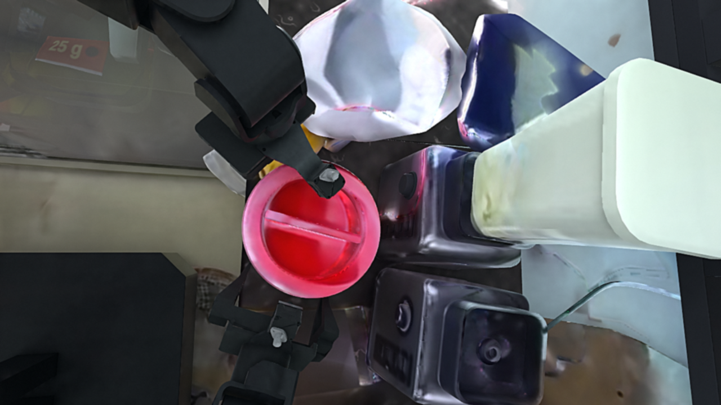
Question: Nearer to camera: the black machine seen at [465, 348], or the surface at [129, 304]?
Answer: black machine seen at [465, 348]

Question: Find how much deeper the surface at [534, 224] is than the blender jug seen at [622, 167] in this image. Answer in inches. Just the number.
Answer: 4.0

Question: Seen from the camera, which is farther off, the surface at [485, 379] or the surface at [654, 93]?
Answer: surface at [485, 379]

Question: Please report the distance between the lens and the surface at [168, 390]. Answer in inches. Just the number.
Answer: 36.6

